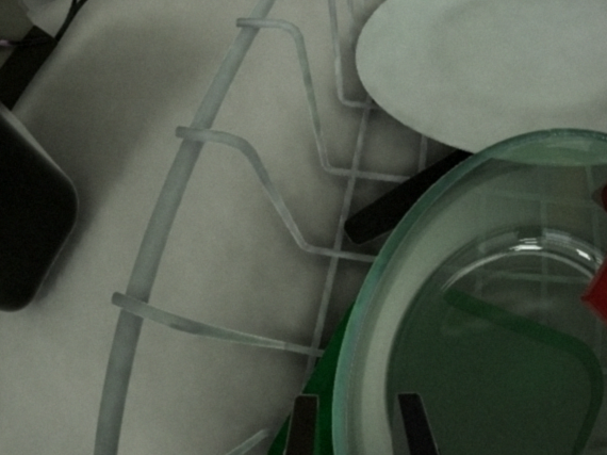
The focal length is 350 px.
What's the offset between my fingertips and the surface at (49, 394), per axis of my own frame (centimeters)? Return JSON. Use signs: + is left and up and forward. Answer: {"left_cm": 18.6, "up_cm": -7.0, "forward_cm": 4.7}
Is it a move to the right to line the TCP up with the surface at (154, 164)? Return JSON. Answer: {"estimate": false}
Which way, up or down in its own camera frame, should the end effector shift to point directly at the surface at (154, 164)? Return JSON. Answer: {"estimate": "up"}
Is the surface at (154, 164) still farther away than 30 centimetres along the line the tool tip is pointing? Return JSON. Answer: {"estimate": false}
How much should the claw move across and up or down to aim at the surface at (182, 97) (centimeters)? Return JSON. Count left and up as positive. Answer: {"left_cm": 11.7, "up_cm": 11.6}
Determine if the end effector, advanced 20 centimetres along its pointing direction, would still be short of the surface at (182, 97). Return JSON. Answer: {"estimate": false}
